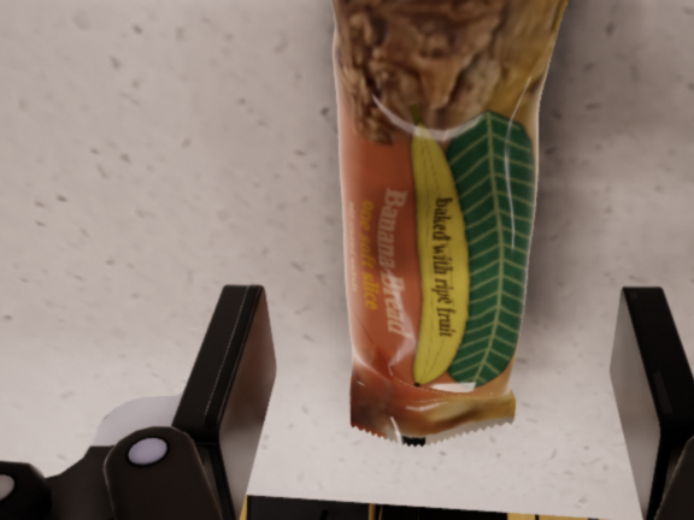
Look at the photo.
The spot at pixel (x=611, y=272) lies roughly 0.063 m from the fingertips.
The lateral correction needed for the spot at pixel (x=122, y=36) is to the left.
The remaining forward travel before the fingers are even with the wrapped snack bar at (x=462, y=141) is 0.015 m.
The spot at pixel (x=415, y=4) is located 0.057 m from the end effector's fingertips.
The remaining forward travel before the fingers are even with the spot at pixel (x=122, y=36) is 0.043 m.
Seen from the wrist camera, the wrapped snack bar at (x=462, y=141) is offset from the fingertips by 0.003 m to the right.
